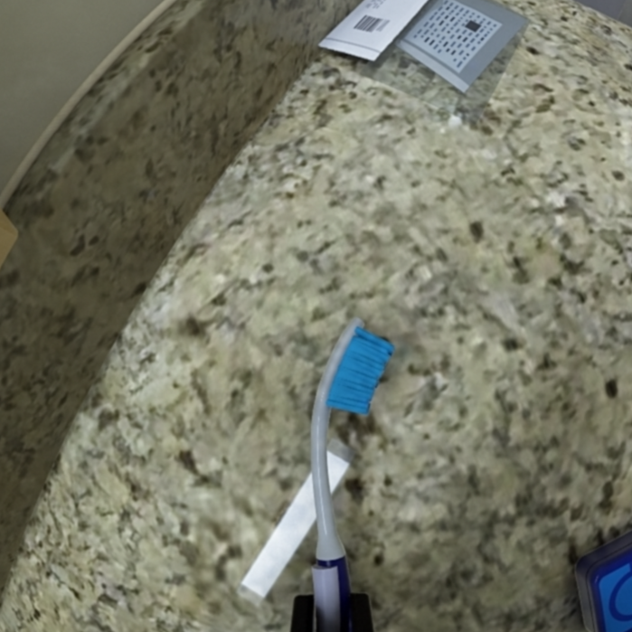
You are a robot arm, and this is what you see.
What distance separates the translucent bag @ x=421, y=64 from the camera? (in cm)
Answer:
18.6 cm.
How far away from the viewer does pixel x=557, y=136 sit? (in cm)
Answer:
17.0 cm.
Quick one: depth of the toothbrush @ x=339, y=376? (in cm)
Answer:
12.5 cm.
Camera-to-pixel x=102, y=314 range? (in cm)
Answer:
16.2 cm.
